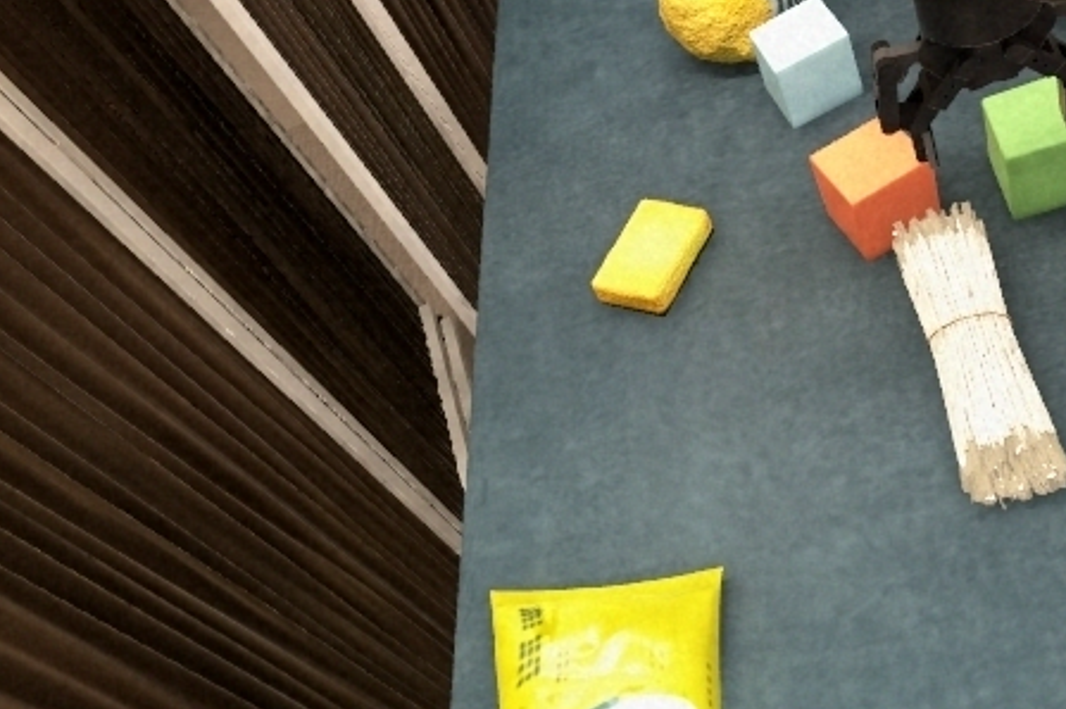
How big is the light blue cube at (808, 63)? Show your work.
Real size: about 9.5 cm
Edges: (782, 14), (832, 109)
Size in the image = sqrt((832 - 782)^2 + (109 - 14)^2) = 107 px
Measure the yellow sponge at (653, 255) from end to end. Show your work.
Real size: about 10.5 cm
Edges: (623, 308), (682, 205)
Size in the image = sqrt((682 - 623)^2 + (308 - 205)^2) = 119 px
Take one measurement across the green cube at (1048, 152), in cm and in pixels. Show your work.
Real size: about 9.7 cm
Edges: (1028, 83), (1065, 206)
Size in the image = sqrt((1065 - 1028)^2 + (206 - 83)^2) = 128 px
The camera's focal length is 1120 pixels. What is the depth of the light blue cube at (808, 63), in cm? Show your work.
Distance = focal length * real size / size in the image = 1120 * 9.5 / 107 = 99.4 cm
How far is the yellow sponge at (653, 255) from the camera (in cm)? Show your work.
Distance = focal length * real size / size in the image = 1120 * 10.5 / 119 = 98.8 cm
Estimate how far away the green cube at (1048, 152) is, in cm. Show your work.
Distance = focal length * real size / size in the image = 1120 * 9.7 / 128 = 84.9 cm
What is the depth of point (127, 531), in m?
0.998
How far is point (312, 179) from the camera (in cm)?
175.5
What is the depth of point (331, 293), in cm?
157.4
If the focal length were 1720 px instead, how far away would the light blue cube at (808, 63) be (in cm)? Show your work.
Distance = focal length * real size / size in the image = 1720 * 9.5 / 107 = 152.7 cm
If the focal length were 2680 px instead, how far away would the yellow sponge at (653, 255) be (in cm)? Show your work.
Distance = focal length * real size / size in the image = 2680 * 10.5 / 119 = 236.5 cm
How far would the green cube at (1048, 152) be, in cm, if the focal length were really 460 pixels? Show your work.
Distance = focal length * real size / size in the image = 460 * 9.7 / 128 = 34.9 cm
